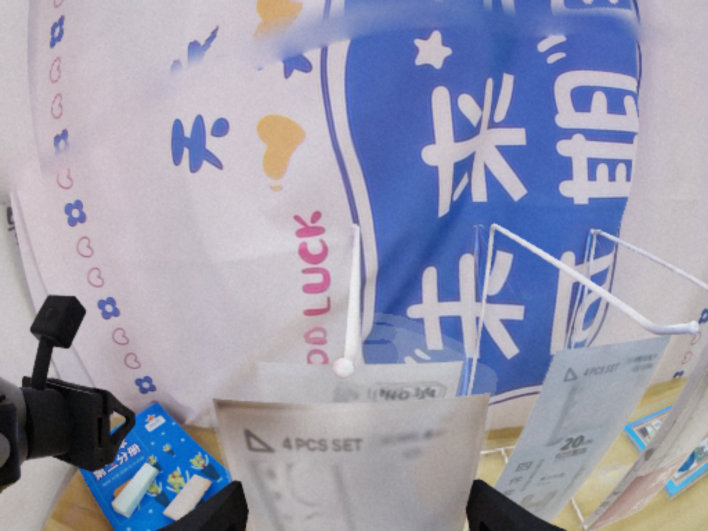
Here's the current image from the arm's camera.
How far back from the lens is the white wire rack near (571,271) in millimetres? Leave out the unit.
161
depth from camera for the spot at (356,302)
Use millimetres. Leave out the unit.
134
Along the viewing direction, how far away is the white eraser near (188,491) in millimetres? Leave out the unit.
284
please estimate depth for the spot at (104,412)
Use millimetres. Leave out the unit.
216
